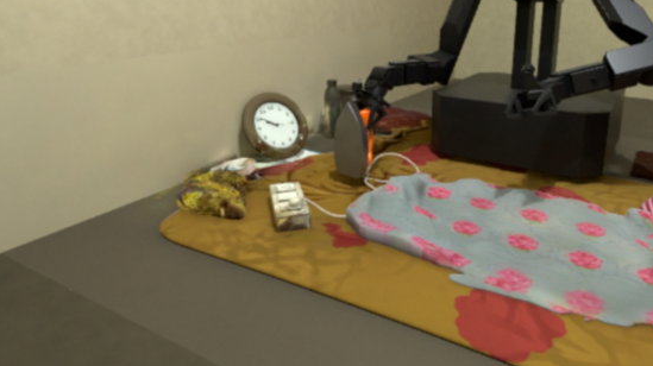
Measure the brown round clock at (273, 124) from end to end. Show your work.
Physical size ≈ 25.2 cm
Edges: (249, 101), (300, 151)
Size in pixels = √((300 − 249)² + (151 − 101)²) = 71 px
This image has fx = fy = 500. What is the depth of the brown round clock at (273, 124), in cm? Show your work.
Depth = focal length × physical size / size in pixels = 500 × 25.2 / 71 = 177.5 cm
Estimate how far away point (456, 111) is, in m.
1.746
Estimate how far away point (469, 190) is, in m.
1.522
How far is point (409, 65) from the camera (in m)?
1.660
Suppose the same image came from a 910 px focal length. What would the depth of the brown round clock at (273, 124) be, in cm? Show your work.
Depth = focal length × physical size / size in pixels = 910 × 25.2 / 71 = 323.0 cm
